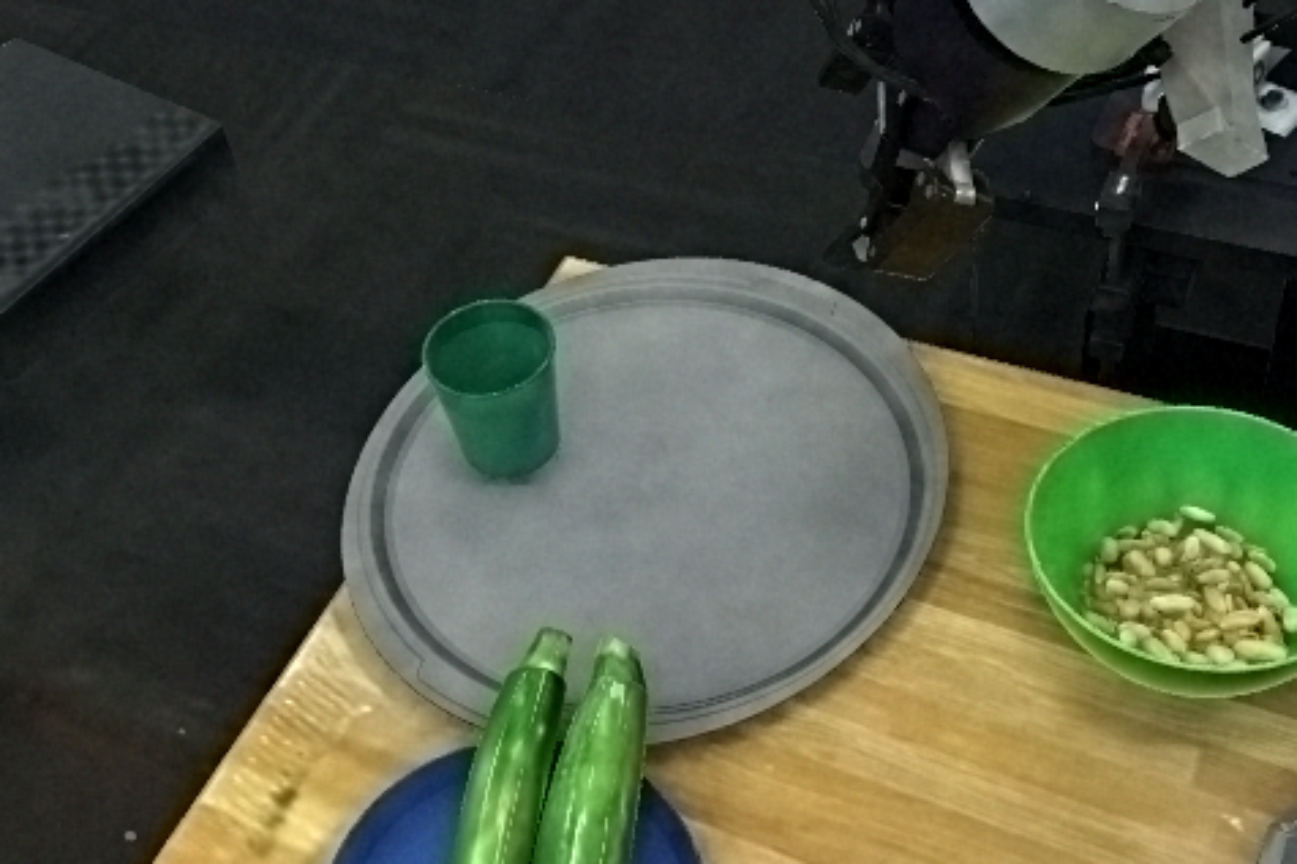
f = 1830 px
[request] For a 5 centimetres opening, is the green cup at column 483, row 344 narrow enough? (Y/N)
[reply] N.
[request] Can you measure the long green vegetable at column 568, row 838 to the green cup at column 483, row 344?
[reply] ~32.2 centimetres.
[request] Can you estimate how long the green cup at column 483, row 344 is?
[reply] ~10.0 centimetres.
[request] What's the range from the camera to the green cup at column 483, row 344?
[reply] ~105.6 centimetres.
